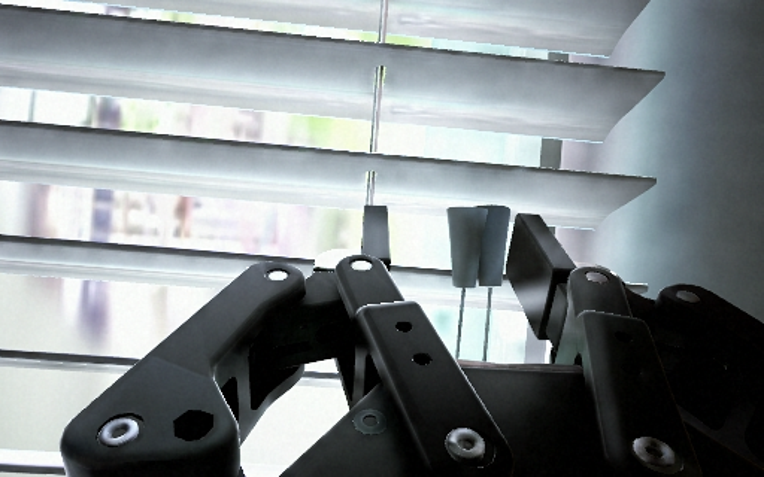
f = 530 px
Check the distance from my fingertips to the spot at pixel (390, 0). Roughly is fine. 13 cm
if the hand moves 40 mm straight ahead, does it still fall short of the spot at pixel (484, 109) yes
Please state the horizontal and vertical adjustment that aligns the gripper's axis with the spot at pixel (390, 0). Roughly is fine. 2 cm left and 7 cm up
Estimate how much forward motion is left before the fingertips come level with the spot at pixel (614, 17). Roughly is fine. 11 cm
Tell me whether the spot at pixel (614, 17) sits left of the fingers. no
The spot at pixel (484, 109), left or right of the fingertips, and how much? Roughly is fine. 3 cm right
